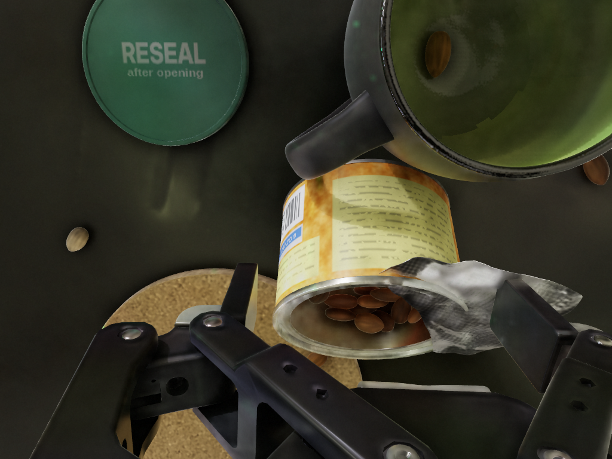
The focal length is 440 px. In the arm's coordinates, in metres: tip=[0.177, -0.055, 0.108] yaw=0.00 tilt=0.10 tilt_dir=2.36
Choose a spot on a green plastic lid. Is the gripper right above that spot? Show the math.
Green plastic lid: pixel (175, 79)
Where the gripper would land: (363, 251)
Error right in the image ≈ -0.103 m
Error up in the image ≈ 0.071 m
Image right, in the arm's axes = (cos(yaw), sin(yaw)) = (cos(0.00), sin(0.00)) = (1.000, 0.000)
Image up, in the arm's axes = (-sin(yaw), cos(yaw)) = (0.000, 1.000)
Move = error right * image right + error up * image up = -0.103 * (1.000, 0.000) + 0.071 * (0.000, 1.000) = (-0.103, 0.071) m
Goal = tip + move = (0.177, -0.055) + (-0.103, 0.071) = (0.074, 0.016) m
Distance to move = sqrt((-0.103)^2 + 0.071^2) = 0.125 m
Lined up (within 0.02 m)? 0.125 >= 0.02, so no
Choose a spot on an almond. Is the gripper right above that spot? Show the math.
Almond: pixel (365, 321)
Where the gripper would land: (363, 251)
Error right in the image ≈ 0.006 m
Error up in the image ≈ -0.042 m
Image right, in the arm's axes = (cos(yaw), sin(yaw)) = (cos(0.00), sin(0.00)) = (1.000, 0.000)
Image up, in the arm's axes = (-sin(yaw), cos(yaw)) = (0.000, 1.000)
Move = error right * image right + error up * image up = 0.006 * (1.000, 0.000) + (-0.042) * (0.000, 1.000) = (0.006, -0.042) m
Goal = tip + move = (0.177, -0.055) + (0.006, -0.042) = (0.183, -0.097) m
Distance to move = sqrt(0.006^2 + (-0.042)^2) = 0.042 m
Lined up (within 0.02 m)? 0.042 >= 0.02, so no
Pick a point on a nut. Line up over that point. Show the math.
Nut: pixel (437, 60)
Where the gripper would land: (363, 251)
Error right in the image ≈ 0.030 m
Error up in the image ≈ 0.088 m
Image right, in the arm's axes = (cos(yaw), sin(yaw)) = (cos(0.00), sin(0.00)) = (1.000, 0.000)
Image up, in the arm's axes = (-sin(yaw), cos(yaw)) = (0.000, 1.000)
Move = error right * image right + error up * image up = 0.030 * (1.000, 0.000) + 0.088 * (0.000, 1.000) = (0.030, 0.088) m
Goal = tip + move = (0.177, -0.055) + (0.030, 0.088) = (0.207, 0.033) m
Distance to move = sqrt(0.030^2 + 0.088^2) = 0.093 m
Lined up before the move (within 0.02 m)? 0.093 >= 0.02, so no
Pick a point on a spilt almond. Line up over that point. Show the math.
Spilt almond: pixel (73, 240)
Where the gripper would land: (363, 251)
Error right in the image ≈ -0.166 m
Error up in the image ≈ -0.023 m (measured in the arm's xy plane; from this camera angle, the point appears above the landing spot)
Image right, in the arm's axes = (cos(yaw), sin(yaw)) = (cos(0.00), sin(0.00)) = (1.000, 0.000)
Image up, in the arm's axes = (-sin(yaw), cos(yaw)) = (0.000, 1.000)
Move = error right * image right + error up * image up = -0.166 * (1.000, 0.000) + (-0.023) * (0.000, 1.000) = (-0.166, -0.023) m
Goal = tip + move = (0.177, -0.055) + (-0.166, -0.023) = (0.011, -0.078) m
Distance to move = sqrt((-0.166)^2 + (-0.023)^2) = 0.168 m
Lined up before the move (within 0.02 m)? 0.168 >= 0.02, so no
